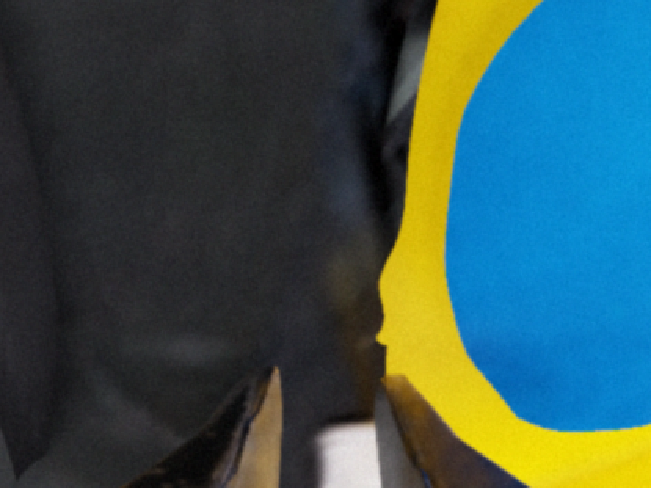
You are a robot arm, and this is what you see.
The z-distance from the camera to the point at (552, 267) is 17.0 centimetres.
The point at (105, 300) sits 15.4 centimetres from the camera.
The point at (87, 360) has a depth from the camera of 15.3 centimetres.
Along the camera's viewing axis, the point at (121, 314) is 15.5 centimetres out.
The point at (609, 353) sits 18.6 centimetres from the camera.
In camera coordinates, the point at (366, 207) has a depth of 16.0 centimetres.
